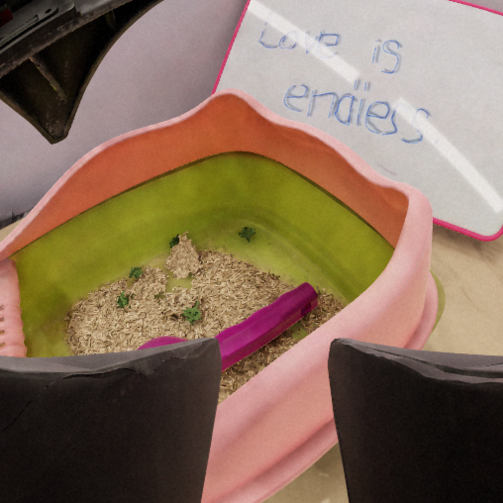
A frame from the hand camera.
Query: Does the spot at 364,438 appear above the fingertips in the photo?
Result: no
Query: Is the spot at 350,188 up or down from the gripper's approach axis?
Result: down
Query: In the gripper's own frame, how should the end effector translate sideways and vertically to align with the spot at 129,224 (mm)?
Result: 149 mm to the left, 88 mm down
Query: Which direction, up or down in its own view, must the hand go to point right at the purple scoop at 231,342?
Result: down
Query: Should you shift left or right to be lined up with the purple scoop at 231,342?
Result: left
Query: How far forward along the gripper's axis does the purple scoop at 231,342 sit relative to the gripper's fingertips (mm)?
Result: 114 mm
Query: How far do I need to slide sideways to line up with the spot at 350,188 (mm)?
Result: 58 mm to the right
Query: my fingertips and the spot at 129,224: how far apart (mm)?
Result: 289 mm
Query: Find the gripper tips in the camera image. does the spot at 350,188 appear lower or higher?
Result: higher
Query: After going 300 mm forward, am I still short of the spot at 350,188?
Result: no
